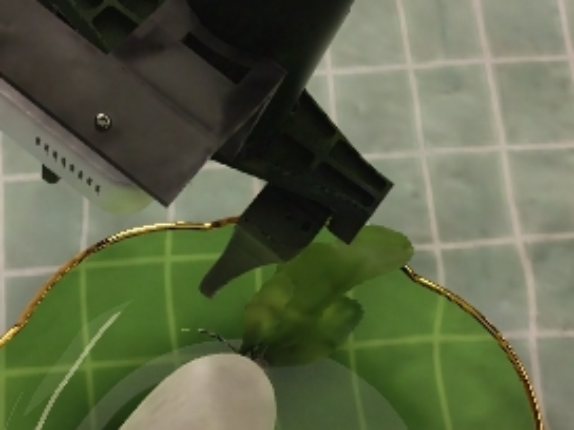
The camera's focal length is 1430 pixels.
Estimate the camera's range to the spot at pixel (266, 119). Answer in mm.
477 millimeters.
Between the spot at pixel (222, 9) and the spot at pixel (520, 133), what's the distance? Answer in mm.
It's about 274 millimeters.
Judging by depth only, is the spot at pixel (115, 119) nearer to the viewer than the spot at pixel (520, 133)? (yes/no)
yes
